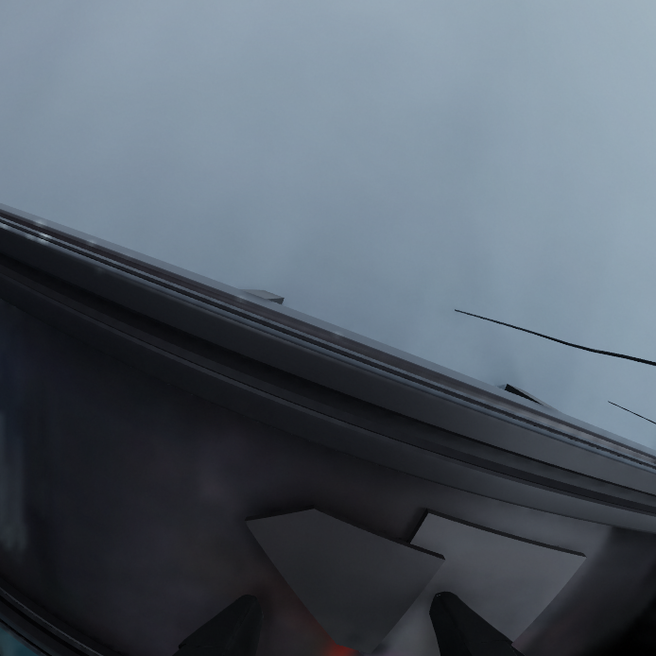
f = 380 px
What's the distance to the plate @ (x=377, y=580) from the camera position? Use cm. 9.8cm
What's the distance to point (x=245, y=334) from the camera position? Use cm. 8.0cm
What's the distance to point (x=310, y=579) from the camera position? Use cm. 9.8cm
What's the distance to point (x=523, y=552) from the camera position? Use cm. 9.9cm
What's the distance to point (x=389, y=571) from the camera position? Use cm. 9.8cm
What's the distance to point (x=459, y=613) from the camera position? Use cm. 8.1cm
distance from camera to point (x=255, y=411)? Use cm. 8.1cm
